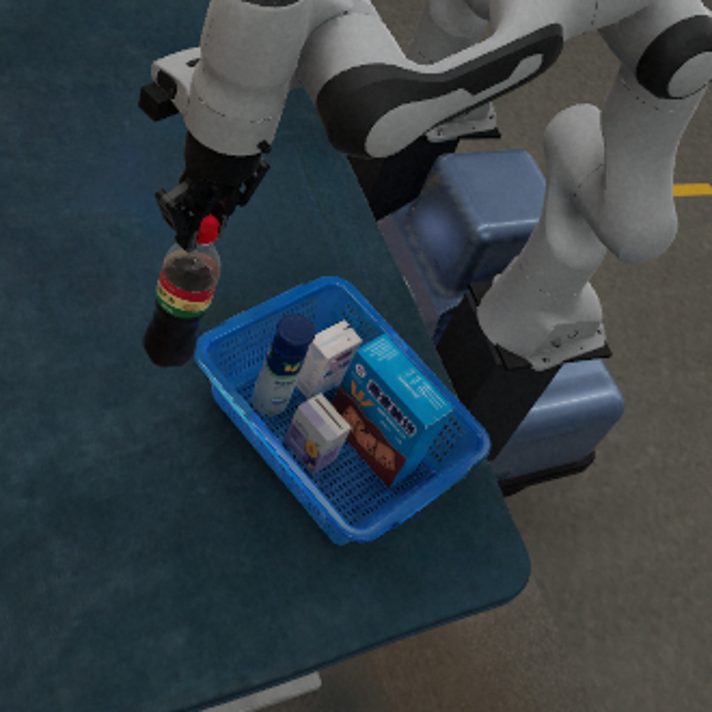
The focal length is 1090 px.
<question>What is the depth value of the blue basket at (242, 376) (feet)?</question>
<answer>5.0 feet</answer>
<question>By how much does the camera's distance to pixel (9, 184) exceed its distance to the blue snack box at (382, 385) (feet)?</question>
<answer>0.8 feet</answer>
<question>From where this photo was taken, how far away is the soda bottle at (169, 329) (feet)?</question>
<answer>4.2 feet</answer>
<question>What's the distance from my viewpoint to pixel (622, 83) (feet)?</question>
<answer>4.3 feet</answer>
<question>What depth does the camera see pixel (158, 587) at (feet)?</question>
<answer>4.4 feet</answer>
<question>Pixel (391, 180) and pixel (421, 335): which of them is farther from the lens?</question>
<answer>Pixel (391, 180)</answer>
